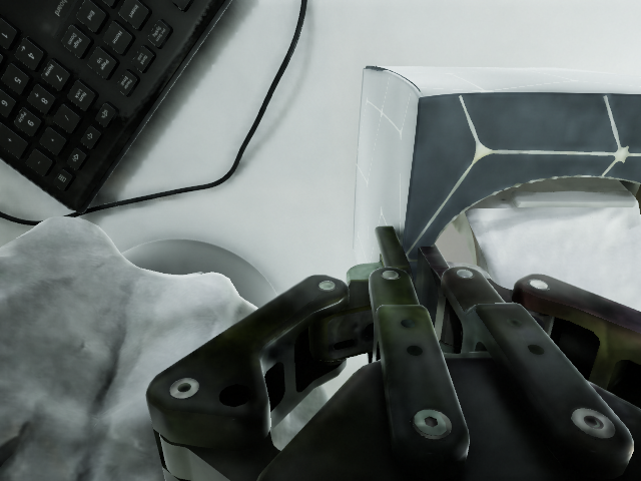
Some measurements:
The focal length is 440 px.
Question: Which is closer to where the photo was taken from, the black keyboard cable at (285, 59) or the surface at (466, 369)?
Answer: The surface at (466, 369).

Question: Which is further into the scene, the surface at (386, 55) or the surface at (389, 325)?
Answer: The surface at (386, 55).

Question: Depth comparison between the surface at (209, 469) and the surface at (172, 89): which is farther?
Answer: The surface at (172, 89).

Question: Estimate how far from the lens the surface at (138, 461) is.
Answer: Around 10.3cm.

Question: Could you estimate how far the surface at (58, 259) is from the camera?
Answer: Around 17.0cm.

